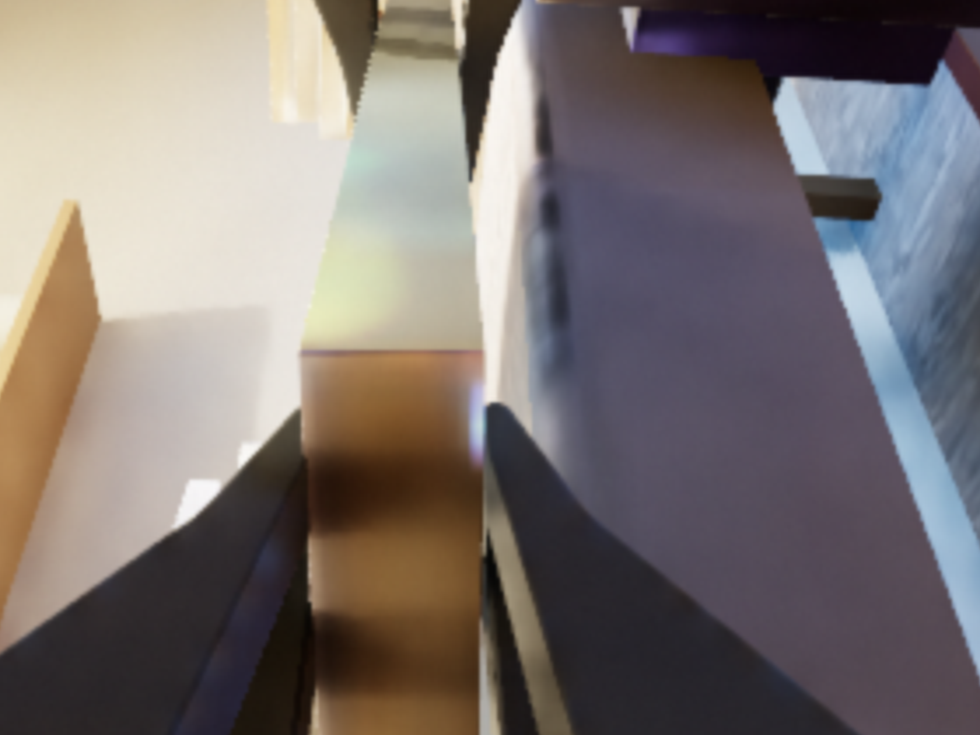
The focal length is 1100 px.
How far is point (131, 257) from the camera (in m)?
1.938
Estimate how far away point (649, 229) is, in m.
0.315
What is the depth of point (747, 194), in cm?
32.9
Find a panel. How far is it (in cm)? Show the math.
Pixel: (400, 484)
Edges: (301, 449), (482, 449)
Size in pixels = 482 - 301 = 181 px
Real size ≈ 1.9 cm
Depth = focal length · real size / size in pixels = 1100 · 1.9 / 181 = 11.5 cm
